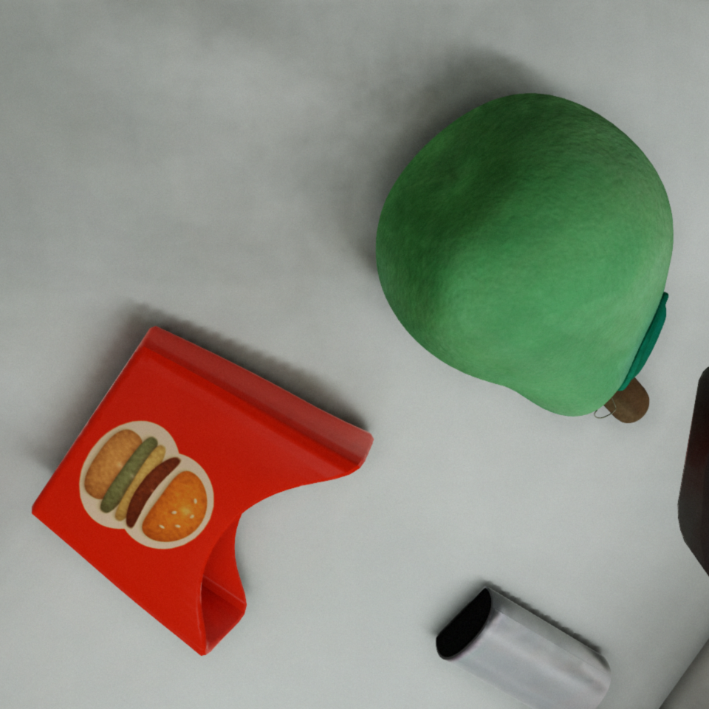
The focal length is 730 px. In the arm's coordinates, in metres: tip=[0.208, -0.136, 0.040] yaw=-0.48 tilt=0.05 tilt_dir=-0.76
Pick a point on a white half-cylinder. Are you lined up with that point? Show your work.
White half-cylinder: pixel (515, 666)
Where the gripper would land: (328, 231)
Offset right in the image ≈ 0.057 m
Offset up in the image ≈ -0.136 m
Image right, in the arm's axes = (cos(yaw), sin(yaw)) = (cos(-0.48), sin(-0.48)) = (0.887, -0.462)
Image up, in the arm's axes = (-sin(yaw), cos(yaw)) = (0.462, 0.887)
Move = offset right × image right + offset up × image up = 0.057 × (0.887, -0.462) + (-0.136) × (0.462, 0.887) = (-0.012, -0.147) m
Target = tip + move = (0.208, -0.136) + (-0.012, -0.147) = (0.196, -0.283) m
Distance to move = √((-0.012)² + (-0.147)²) = 0.147 m
Lined up (within 0.02 m)? 0.147 ≥ 0.02, so no
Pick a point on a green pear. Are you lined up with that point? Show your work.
Green pear: pixel (572, 249)
Where the gripper would land: (328, 231)
Offset right in the image ≈ 0.046 m
Offset up in the image ≈ 0.009 m, after correcting for the viewing angle (in raw pixels, the point is below the landing spot)
Image right, in the arm's axes = (cos(yaw), sin(yaw)) = (cos(-0.48), sin(-0.48)) = (0.887, -0.462)
Image up, in the arm's axes = (-sin(yaw), cos(yaw)) = (0.462, 0.887)
Move = offset right × image right + offset up × image up = 0.046 × (0.887, -0.462) + 0.009 × (0.462, 0.887) = (0.045, -0.013) m
Target = tip + move = (0.208, -0.136) + (0.045, -0.013) = (0.253, -0.149) m
Distance to move = √(0.045² + (-0.013)²) = 0.047 m
Lined up (within 0.02 m)? 0.047 ≥ 0.02, so no
